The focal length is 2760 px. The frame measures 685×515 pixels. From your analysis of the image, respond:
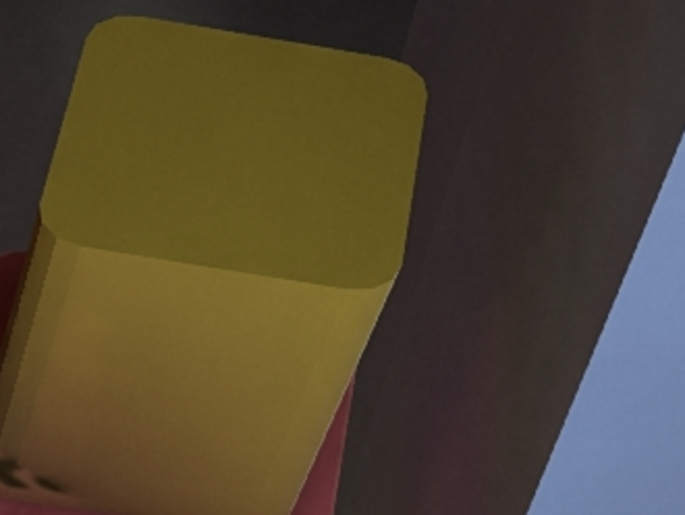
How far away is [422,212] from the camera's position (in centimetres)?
159.6

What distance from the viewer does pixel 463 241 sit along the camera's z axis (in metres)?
1.463

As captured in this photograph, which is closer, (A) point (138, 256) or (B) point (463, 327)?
(A) point (138, 256)

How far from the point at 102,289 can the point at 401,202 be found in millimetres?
135

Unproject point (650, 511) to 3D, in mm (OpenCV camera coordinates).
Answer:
(138, 114, 1246)

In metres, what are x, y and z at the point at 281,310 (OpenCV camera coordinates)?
(-0.026, 0.022, 1.164)

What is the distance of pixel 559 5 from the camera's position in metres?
1.301

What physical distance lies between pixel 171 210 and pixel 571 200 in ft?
0.615

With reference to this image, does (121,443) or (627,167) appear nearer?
(627,167)

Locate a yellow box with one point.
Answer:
(275, 221)

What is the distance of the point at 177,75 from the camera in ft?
3.984

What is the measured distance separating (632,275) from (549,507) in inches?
6.37

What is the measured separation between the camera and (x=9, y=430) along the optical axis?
1245 millimetres

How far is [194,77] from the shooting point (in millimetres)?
1215

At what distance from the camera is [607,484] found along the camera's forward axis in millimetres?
1231

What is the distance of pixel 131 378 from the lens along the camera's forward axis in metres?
1.207

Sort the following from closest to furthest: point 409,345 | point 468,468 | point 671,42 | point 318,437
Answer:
point 671,42
point 318,437
point 468,468
point 409,345

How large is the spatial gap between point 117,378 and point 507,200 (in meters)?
0.253
